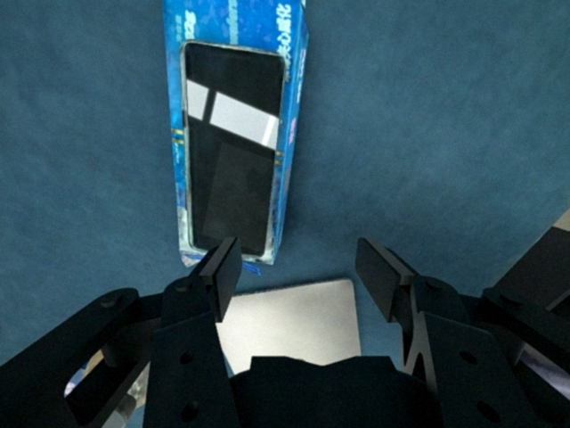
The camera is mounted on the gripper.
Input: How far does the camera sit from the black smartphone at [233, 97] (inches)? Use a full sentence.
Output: The camera sees the black smartphone at [233, 97] at a depth of 5.5 in.
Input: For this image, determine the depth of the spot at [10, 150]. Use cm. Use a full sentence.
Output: The distance between the lens and the spot at [10, 150] is 20.5 cm.
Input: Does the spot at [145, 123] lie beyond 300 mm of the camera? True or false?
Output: false
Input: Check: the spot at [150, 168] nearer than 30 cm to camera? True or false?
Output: true
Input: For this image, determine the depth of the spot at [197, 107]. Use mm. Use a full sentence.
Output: In camera coordinates, the spot at [197, 107] has a depth of 142 mm.
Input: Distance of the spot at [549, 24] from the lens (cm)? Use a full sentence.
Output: The distance between the lens and the spot at [549, 24] is 16.5 cm.
